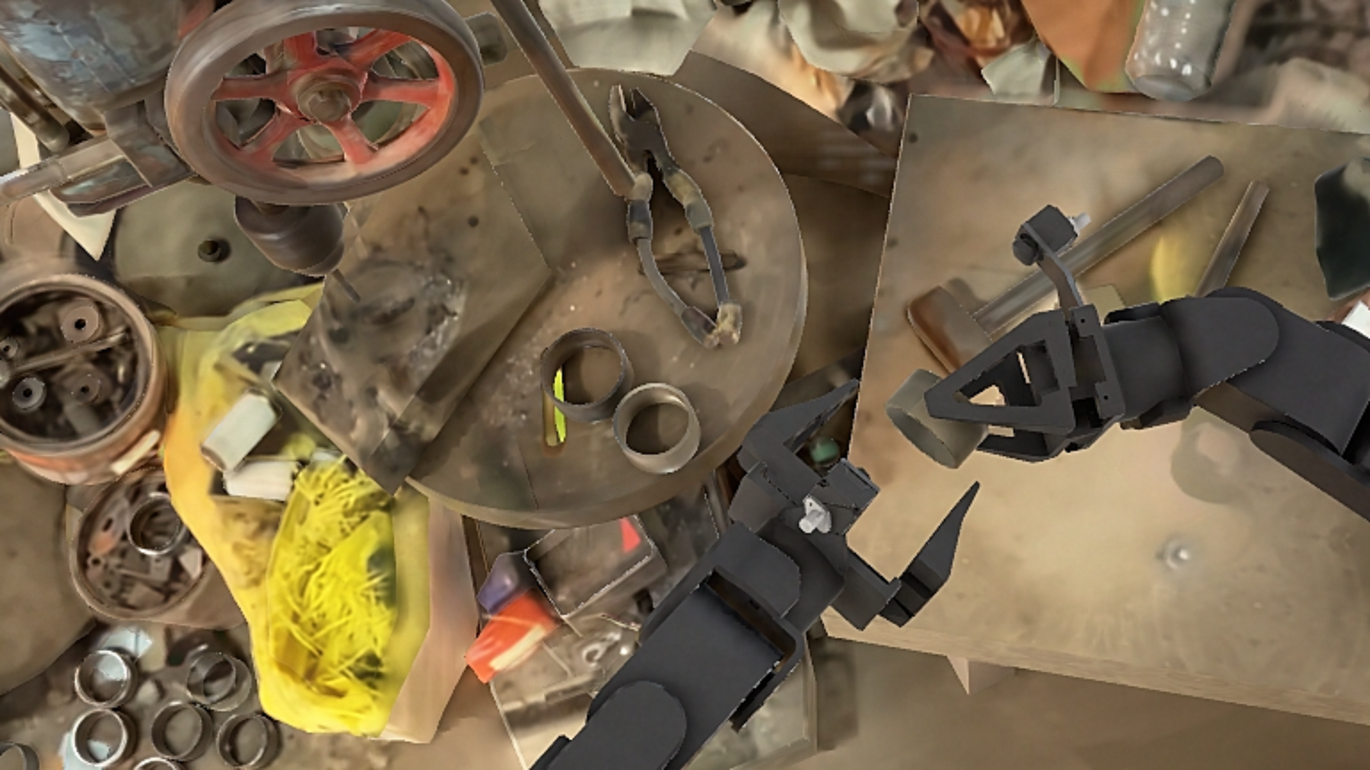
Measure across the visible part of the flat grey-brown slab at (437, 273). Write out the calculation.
Actual span ≈ 21.7 cm
Opposite edges: (324, 434), (502, 183)
Span in the image = √((502 - 324)² + (434 - 183)²) = 308 px
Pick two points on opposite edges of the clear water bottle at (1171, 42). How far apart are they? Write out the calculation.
Actual span ≈ 7.7 cm
Opposite edges: (1136, 32), (1219, 56)
Span in the image = √((1219 - 1136)² + (56 - 32)²) = 86 px
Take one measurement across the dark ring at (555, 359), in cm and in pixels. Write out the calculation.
Actual span ≈ 6.2 cm
Opposite edges: (555, 406), (618, 343)
Span in the image = √((618 - 555)² + (406 - 343)²) = 89 px
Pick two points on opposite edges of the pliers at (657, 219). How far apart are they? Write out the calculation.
Actual span ≈ 5.9 cm
Opposite edges: (628, 229), (706, 204)
Span in the image = √((706 - 628)² + (229 - 204)²) = 82 px
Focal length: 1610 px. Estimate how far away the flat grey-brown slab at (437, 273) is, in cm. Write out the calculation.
Depth = focal length × actual span / span in the image = 1610 × 21.7 / 308 = 113.4 cm
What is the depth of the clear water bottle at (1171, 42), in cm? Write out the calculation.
Depth = focal length × actual span / span in the image = 1610 × 7.7 / 86 = 144.2 cm
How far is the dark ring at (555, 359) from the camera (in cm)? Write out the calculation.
Depth = focal length × actual span / span in the image = 1610 × 6.2 / 89 = 112.2 cm
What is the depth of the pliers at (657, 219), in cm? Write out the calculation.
Depth = focal length × actual span / span in the image = 1610 × 5.9 / 82 = 115.8 cm
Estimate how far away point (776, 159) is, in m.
1.897
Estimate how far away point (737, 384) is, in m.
1.123
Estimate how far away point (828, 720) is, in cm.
170.3
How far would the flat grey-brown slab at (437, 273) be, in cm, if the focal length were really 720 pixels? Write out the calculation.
Depth = focal length × actual span / span in the image = 720 × 21.7 / 308 = 50.7 cm
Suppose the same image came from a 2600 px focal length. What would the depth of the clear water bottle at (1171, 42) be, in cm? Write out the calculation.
Depth = focal length × actual span / span in the image = 2600 × 7.7 / 86 = 232.8 cm
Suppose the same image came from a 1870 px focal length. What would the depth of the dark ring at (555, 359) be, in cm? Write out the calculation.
Depth = focal length × actual span / span in the image = 1870 × 6.2 / 89 = 130.3 cm
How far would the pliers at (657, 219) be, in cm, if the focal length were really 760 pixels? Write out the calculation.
Depth = focal length × actual span / span in the image = 760 × 5.9 / 82 = 54.7 cm
